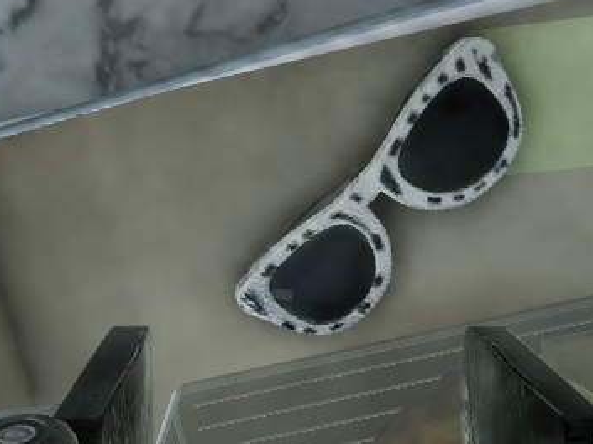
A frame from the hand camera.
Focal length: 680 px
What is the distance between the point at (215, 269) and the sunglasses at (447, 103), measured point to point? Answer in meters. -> roughly 0.100 m
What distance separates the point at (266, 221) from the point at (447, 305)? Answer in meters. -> roughly 0.075 m
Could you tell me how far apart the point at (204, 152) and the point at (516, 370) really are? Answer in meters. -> roughly 0.162 m
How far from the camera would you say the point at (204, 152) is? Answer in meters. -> roughly 0.240 m
